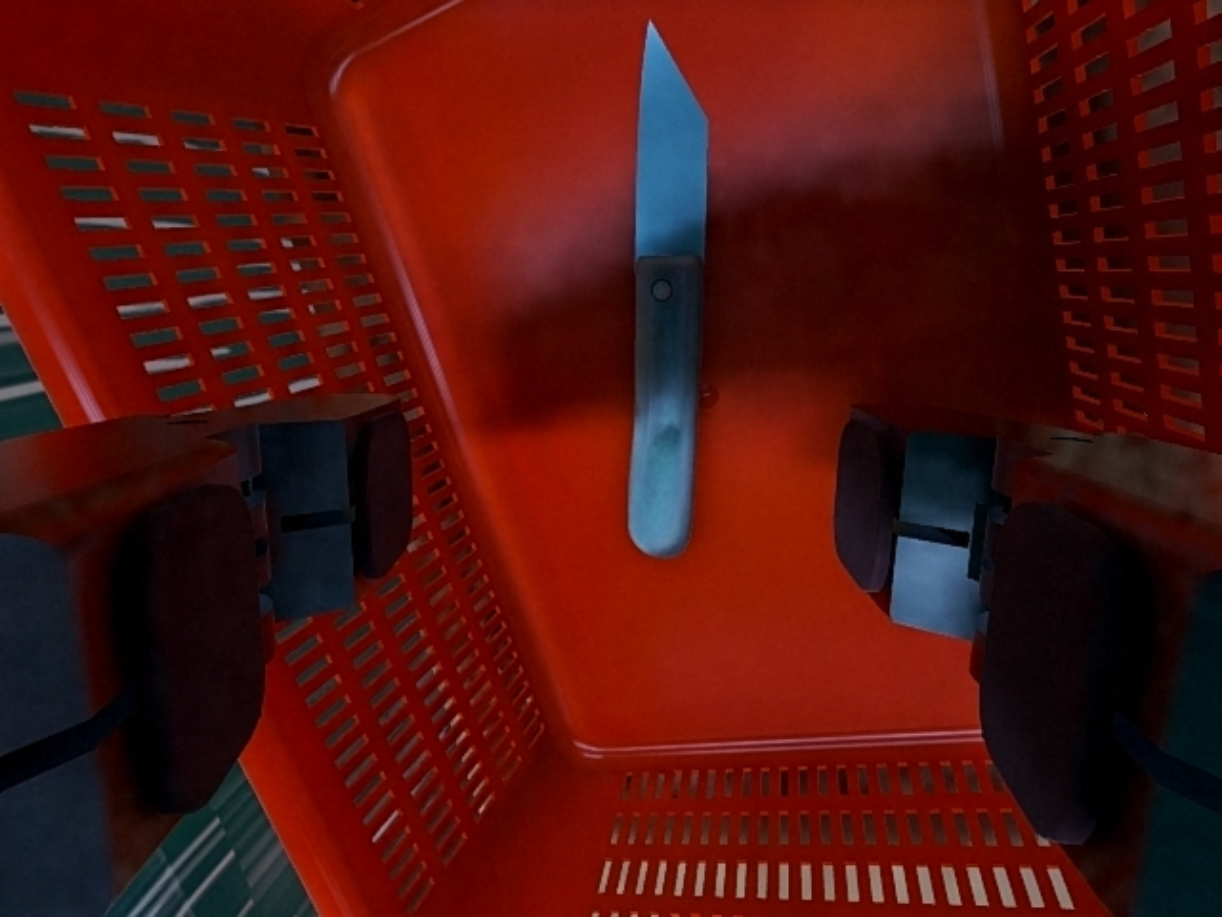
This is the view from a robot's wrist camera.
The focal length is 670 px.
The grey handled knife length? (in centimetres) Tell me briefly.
Best guess, 15.0 centimeters.

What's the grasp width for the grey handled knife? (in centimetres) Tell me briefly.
About 2.0 centimeters across.

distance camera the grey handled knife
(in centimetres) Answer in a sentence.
I'd say 20.6 centimeters.

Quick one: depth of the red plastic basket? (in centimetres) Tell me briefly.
Estimated at 20.8 centimeters.

